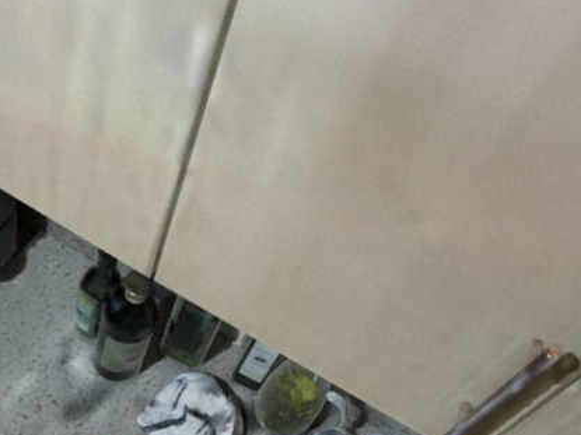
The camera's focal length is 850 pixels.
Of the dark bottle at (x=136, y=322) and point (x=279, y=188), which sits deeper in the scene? The dark bottle at (x=136, y=322)
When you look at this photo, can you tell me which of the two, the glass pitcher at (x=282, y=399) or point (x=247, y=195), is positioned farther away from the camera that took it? The glass pitcher at (x=282, y=399)
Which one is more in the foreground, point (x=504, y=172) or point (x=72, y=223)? Point (x=504, y=172)
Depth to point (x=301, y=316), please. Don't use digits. Seven hundred seventy-six millimetres
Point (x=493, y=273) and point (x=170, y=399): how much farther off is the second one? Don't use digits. Seven hundred two millimetres
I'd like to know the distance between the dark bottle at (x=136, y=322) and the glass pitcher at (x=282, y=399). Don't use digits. Two hundred sixty-one millimetres
